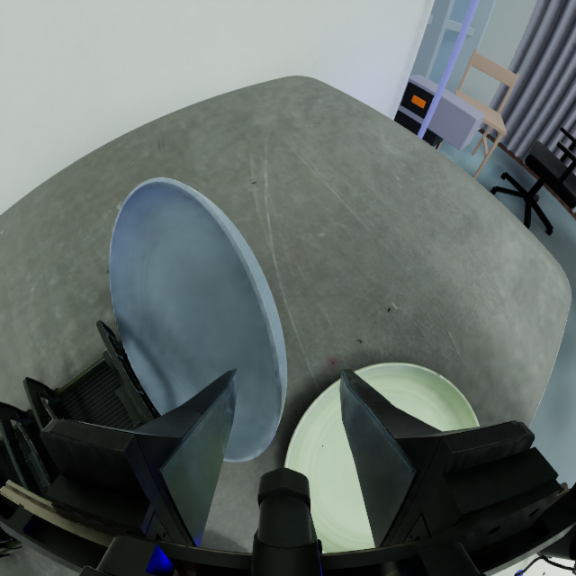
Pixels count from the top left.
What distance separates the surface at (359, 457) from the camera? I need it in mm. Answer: ~91 millimetres
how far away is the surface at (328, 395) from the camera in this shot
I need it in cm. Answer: ~24.4 centimetres
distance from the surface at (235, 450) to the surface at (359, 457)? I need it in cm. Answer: ~11.5 centimetres
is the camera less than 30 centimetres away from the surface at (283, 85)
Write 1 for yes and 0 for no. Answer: 0
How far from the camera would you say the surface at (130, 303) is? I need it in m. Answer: ~0.241 metres
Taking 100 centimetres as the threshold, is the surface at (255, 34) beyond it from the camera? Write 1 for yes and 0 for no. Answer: 0
